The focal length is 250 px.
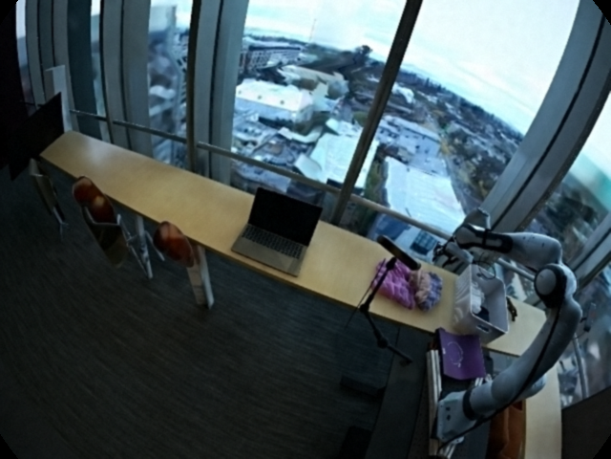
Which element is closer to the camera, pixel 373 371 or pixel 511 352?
pixel 511 352

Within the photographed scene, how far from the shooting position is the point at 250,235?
121.0cm

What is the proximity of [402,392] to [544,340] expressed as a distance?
0.579m

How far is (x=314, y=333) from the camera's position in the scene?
1.707m

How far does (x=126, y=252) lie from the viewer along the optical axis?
1.326m

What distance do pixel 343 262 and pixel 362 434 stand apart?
3.512ft

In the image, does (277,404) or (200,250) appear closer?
(200,250)

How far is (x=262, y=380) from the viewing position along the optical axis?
1.393m

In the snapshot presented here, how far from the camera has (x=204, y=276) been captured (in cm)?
138.3

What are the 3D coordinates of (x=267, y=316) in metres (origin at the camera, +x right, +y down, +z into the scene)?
(-0.269, 0.623, 1.722)

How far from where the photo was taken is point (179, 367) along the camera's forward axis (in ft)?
4.292

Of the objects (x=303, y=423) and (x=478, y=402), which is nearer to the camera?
(x=478, y=402)

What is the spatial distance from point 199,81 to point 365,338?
2.024m

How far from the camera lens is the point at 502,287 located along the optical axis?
114.6cm

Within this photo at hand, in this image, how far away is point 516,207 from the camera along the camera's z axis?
1.106 m

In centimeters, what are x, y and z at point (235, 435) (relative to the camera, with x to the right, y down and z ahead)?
(-41.1, 120.4, 109.9)

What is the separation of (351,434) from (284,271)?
1.082 meters
